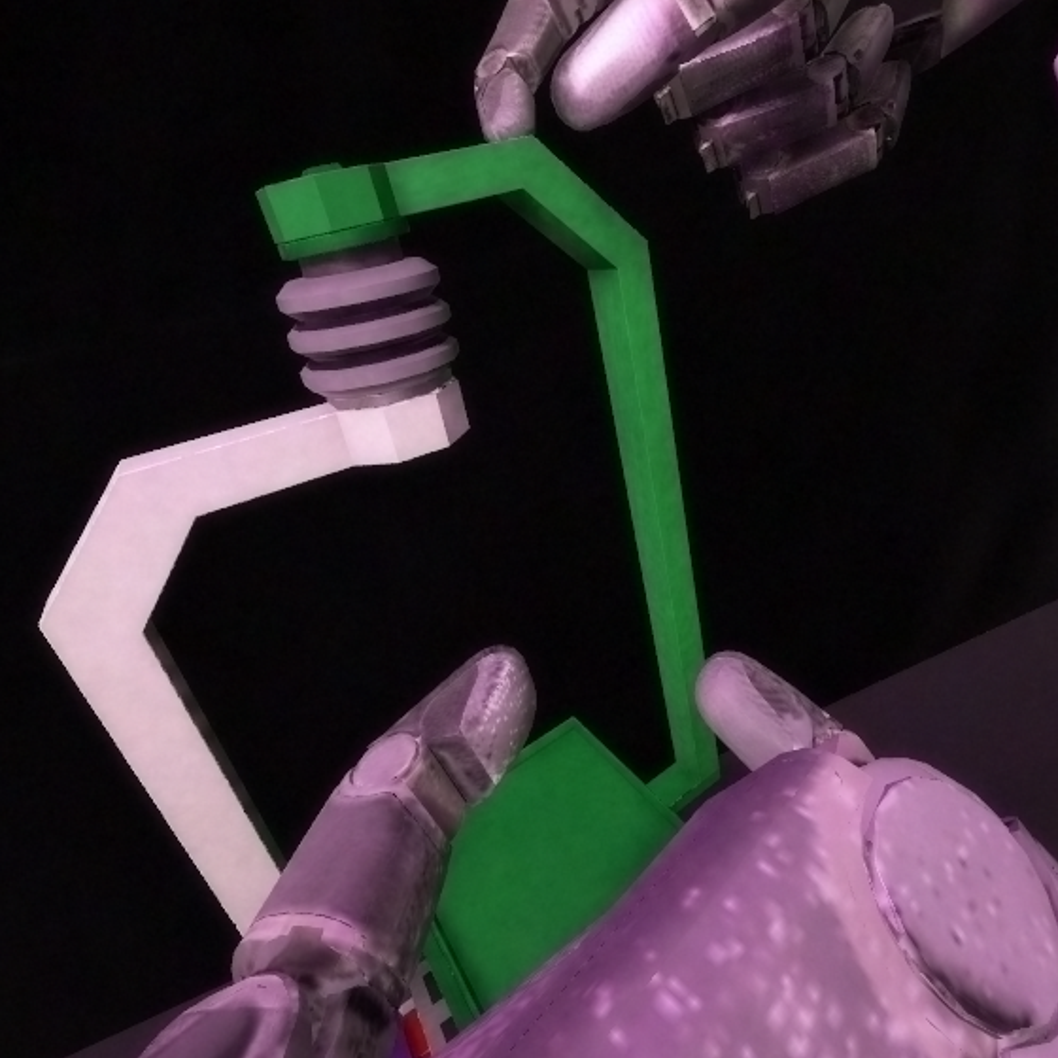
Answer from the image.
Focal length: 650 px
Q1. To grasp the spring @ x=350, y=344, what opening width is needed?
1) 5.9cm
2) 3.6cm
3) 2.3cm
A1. 2)

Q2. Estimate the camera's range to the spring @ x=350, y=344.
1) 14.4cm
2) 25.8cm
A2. 1)

